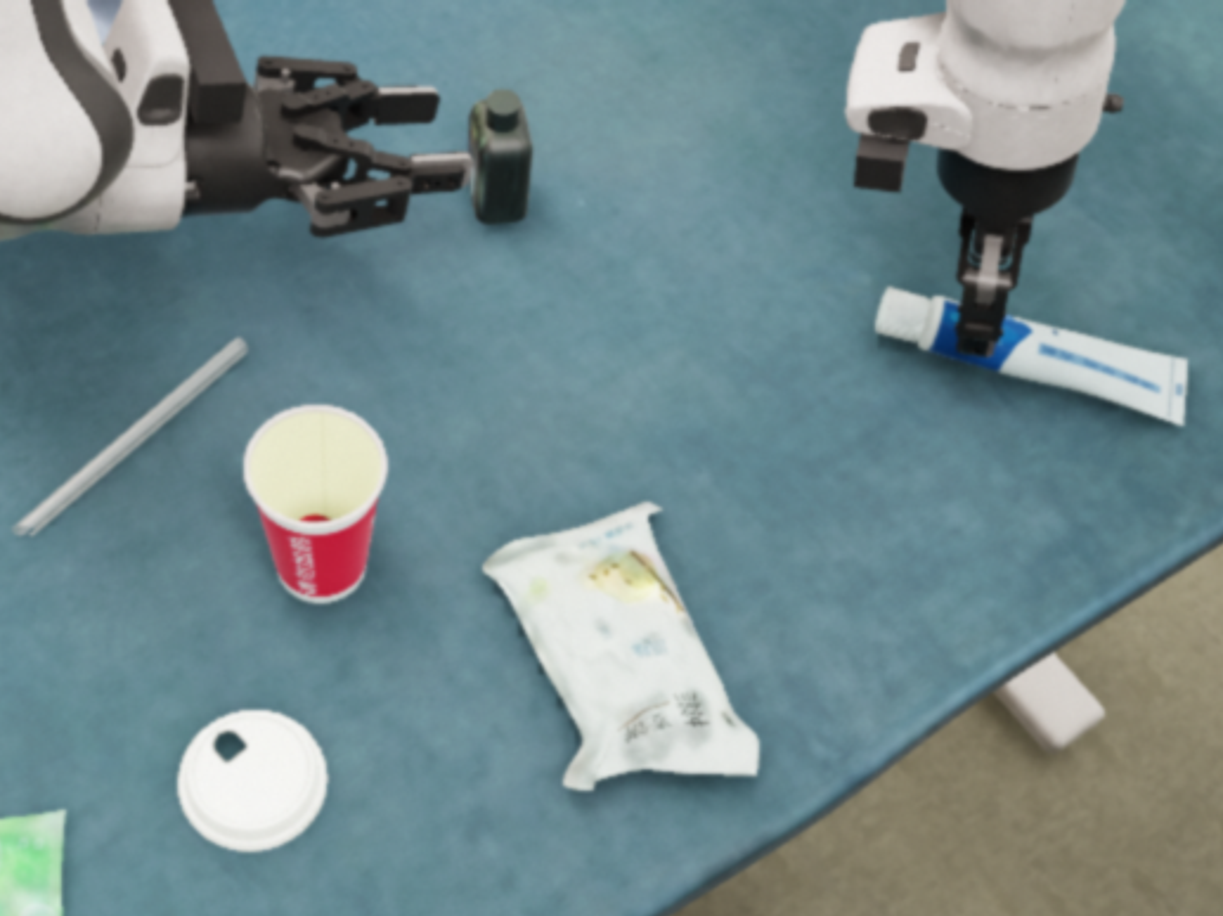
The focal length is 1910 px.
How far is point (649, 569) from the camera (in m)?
1.082
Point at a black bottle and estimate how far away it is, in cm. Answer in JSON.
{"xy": [509, 162], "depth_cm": 118.3}
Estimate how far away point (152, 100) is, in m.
0.997
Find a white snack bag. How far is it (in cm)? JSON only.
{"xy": [597, 635], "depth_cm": 105.3}
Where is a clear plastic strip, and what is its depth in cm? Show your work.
Position in the image: (178, 403)
Edge pixels: (19, 534), (244, 343)
Span in the image = sqrt((244 - 19)^2 + (534 - 343)^2) = 295 px
Real span ≈ 17.9 cm
Depth = focal length * real span / span in the image = 1910 * 17.9 / 295 = 115.9 cm
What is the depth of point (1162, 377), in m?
1.188
